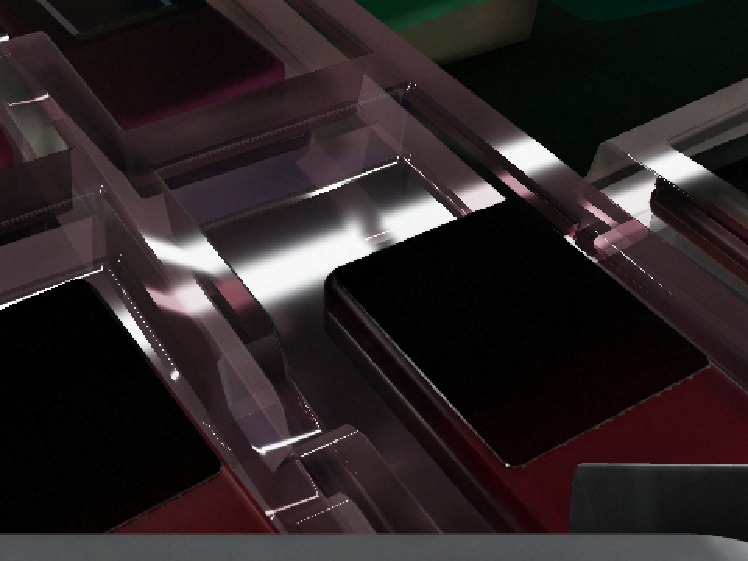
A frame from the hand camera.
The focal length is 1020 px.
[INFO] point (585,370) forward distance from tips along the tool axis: 8cm
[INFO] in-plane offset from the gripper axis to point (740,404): Right 8cm / down 1cm
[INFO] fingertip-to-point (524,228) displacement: Right 5cm / up 2cm / forward 12cm
